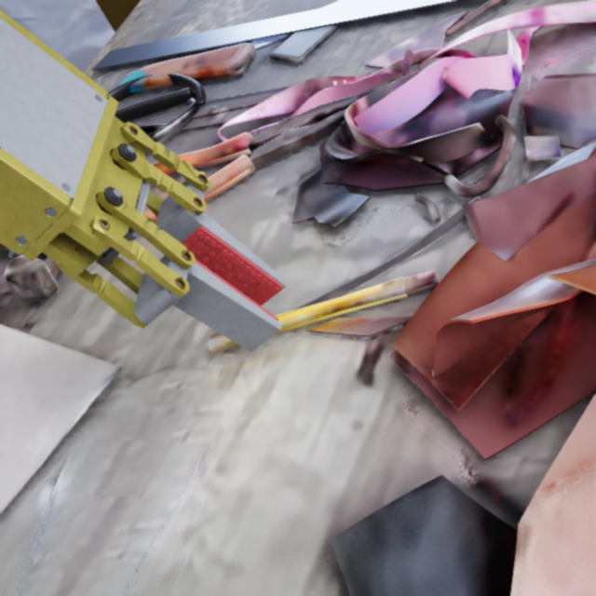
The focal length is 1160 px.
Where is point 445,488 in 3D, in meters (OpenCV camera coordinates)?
(0.059, 0.076, 0.465)

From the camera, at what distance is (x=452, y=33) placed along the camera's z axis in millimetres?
748

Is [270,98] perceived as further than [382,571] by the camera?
Yes

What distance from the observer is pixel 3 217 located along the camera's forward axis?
50.7cm

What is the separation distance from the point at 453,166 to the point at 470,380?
0.17 m

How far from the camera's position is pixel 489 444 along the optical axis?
483mm

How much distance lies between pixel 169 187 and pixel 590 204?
20.5 centimetres

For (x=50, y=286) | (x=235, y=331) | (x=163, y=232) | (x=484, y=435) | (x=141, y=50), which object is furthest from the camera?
(x=141, y=50)

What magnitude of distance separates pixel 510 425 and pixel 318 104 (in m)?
0.33

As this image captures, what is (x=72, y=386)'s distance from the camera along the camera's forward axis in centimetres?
63.8

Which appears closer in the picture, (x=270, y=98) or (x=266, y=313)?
(x=266, y=313)

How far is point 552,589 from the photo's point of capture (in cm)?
39.8

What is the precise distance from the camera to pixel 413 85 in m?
0.68

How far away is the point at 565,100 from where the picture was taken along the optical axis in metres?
0.64

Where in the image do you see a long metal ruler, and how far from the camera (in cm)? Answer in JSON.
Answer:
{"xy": [332, 12], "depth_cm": 83.9}

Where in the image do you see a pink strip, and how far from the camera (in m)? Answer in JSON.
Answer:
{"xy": [372, 120], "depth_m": 0.686}

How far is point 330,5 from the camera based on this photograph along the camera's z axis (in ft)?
2.82

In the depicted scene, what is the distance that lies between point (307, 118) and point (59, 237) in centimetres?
25.4

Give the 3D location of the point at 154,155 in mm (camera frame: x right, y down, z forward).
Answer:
(-72, -71, 577)
